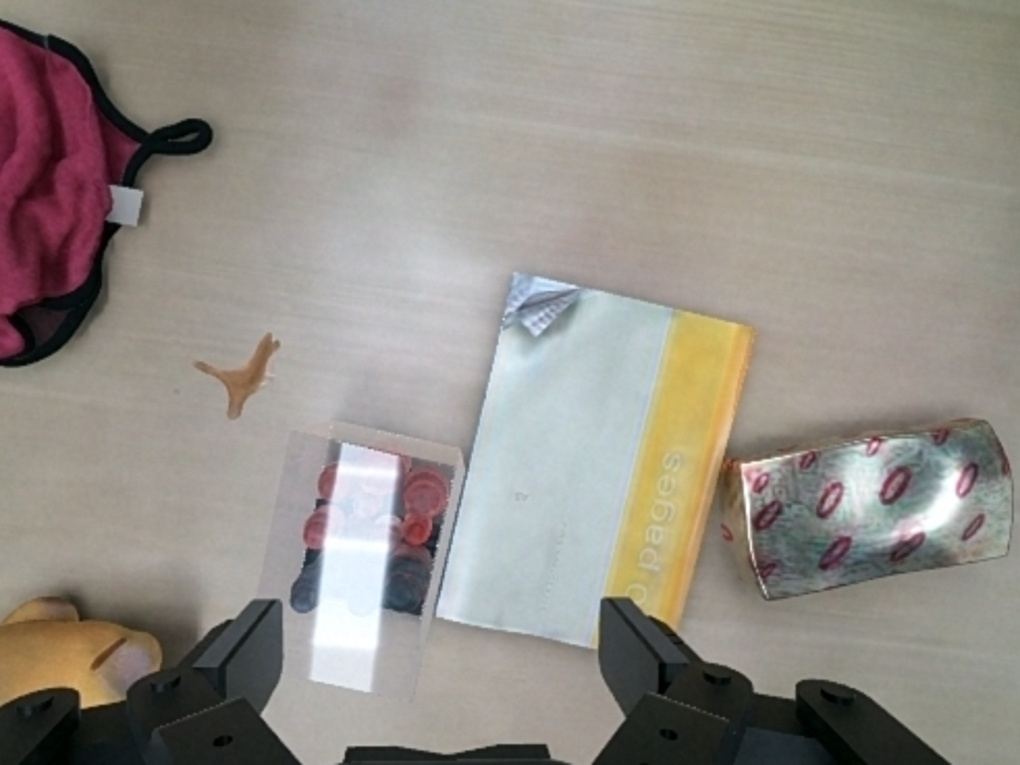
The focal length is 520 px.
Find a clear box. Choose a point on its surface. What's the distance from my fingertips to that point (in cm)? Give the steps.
Where the fingertips would meet: at (442, 624), depth ~ 14.6 cm
Clear box: at (350, 518), depth ~ 23.2 cm
Forward = object depth - fingertip depth = 23.2 - 14.6 = 8.6 cm
Right of the fingertips ~ -4.3 cm
Down from the fingertips ~ -1.4 cm
Straight-line distance = sqrt(forward**2 + right**2 + down**2) = sqrt(8.6**2 + (-4.3)**2 + (-1.4)**2) = 9.7 cm
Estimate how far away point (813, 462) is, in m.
0.288
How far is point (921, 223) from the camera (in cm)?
31.0
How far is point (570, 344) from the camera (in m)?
0.304
